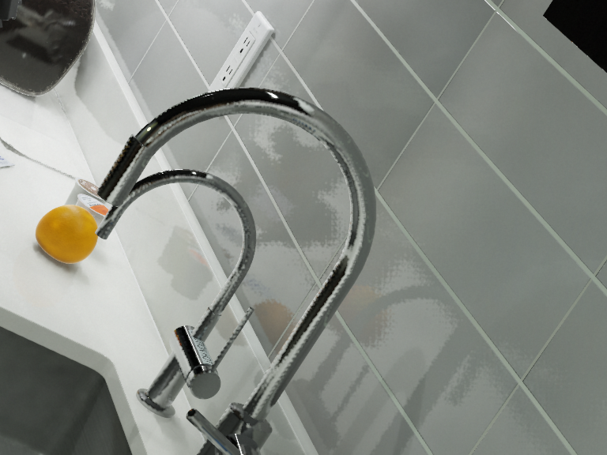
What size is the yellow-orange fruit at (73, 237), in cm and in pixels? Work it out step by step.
Actual size ≈ 6.6 cm
Edge pixels: (47, 212), (90, 254)
Apparent size = sqrt((90 - 47)^2 + (254 - 212)^2) = 60 px
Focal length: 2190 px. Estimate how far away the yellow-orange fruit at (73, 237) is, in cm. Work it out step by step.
Distance = focal length * actual size / apparent size = 2190 * 6.6 / 60 = 240.9 cm
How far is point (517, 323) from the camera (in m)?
1.790
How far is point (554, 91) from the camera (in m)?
1.900
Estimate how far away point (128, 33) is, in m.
2.965
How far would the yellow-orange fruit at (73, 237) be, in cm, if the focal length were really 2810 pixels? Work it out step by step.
Distance = focal length * actual size / apparent size = 2810 * 6.6 / 60 = 309.1 cm
